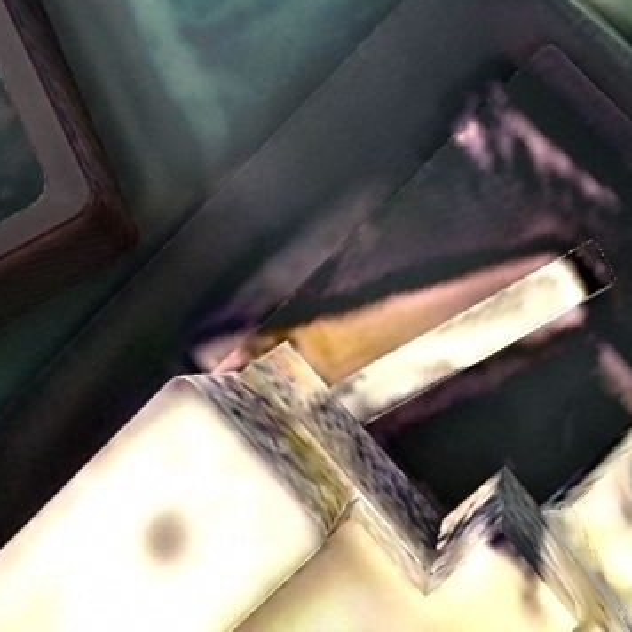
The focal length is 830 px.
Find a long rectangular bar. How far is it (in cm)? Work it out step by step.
Position in the image: (506, 325)
Endpoints: (461, 312), (486, 356)
Apparent size = √((486 − 461)² + (356 − 312)²) = 51 px
True size ≈ 1.2 cm
Distance from the camera = focal length × true size ÷ apparent size = 830 × 1.2 ÷ 51 = 19.5 cm
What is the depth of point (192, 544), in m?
0.132
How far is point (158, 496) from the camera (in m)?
0.133
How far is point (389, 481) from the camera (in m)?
0.181
